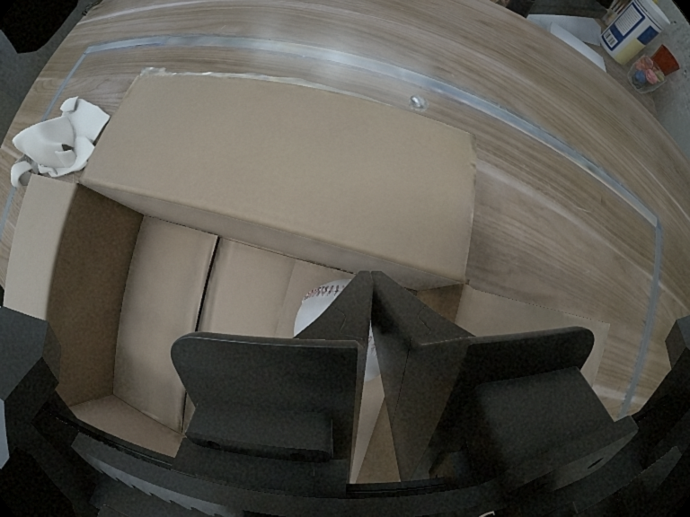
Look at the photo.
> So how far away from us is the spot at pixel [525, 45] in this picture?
27.9 centimeters
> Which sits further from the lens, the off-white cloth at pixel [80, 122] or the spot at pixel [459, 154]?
the off-white cloth at pixel [80, 122]
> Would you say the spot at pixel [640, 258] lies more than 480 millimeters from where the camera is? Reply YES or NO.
NO
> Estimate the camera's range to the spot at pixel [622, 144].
26.4 centimeters
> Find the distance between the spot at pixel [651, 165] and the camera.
26.3 centimeters
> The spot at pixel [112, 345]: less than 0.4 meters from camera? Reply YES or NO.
YES
